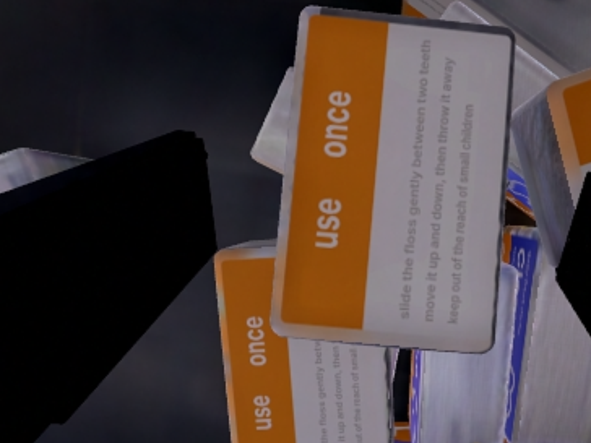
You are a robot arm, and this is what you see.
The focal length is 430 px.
Prompt: Give me the direct distance from the box at column 374, row 177 to the spot at column 565, row 419. Round it.
Response: It comes to 5 in.

Prompt: Are the camera and the box at column 374, row 177 separated by more than 10 in? (yes/no)
Response: No

Prompt: Give the depth of the spot at column 372, row 237 relative to the camera. Round it.
Response: The camera is 4 in from the spot at column 372, row 237.

Prompt: I want to know how far the spot at column 358, row 78 is from the camera. Round it.
Response: Estimated at 4 in.

Prompt: Check which of the spot at column 314, row 438 and the spot at column 335, row 284 is farther from the camera.
Response: The spot at column 314, row 438 is farther.

